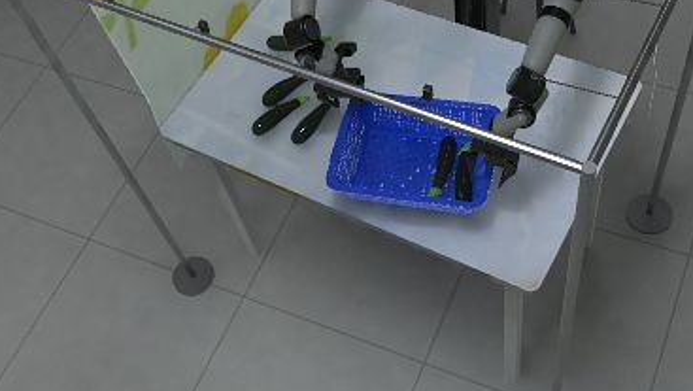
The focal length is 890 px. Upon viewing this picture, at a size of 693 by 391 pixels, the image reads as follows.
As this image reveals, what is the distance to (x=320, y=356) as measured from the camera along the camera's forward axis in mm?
2679

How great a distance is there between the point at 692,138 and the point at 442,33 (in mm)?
1062

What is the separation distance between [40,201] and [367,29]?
1.46m

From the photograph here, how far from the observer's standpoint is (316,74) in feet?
4.75

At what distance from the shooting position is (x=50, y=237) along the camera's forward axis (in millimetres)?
3052

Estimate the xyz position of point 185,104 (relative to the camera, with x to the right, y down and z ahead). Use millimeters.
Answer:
(-420, -237, 2318)

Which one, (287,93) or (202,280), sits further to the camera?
(202,280)

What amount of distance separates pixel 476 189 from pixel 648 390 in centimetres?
91.1

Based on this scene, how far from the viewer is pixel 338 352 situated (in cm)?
267.6

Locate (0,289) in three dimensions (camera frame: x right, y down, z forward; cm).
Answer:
(-115.7, 31.6, 296.9)

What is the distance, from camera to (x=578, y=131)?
6.878ft

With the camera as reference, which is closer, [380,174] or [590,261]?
[380,174]

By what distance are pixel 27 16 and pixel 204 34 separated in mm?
533

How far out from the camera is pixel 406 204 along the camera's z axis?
6.691 feet

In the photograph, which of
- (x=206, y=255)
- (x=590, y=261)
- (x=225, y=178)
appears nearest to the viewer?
(x=225, y=178)

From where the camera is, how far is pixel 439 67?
2.26 metres

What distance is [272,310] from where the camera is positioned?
2.78m

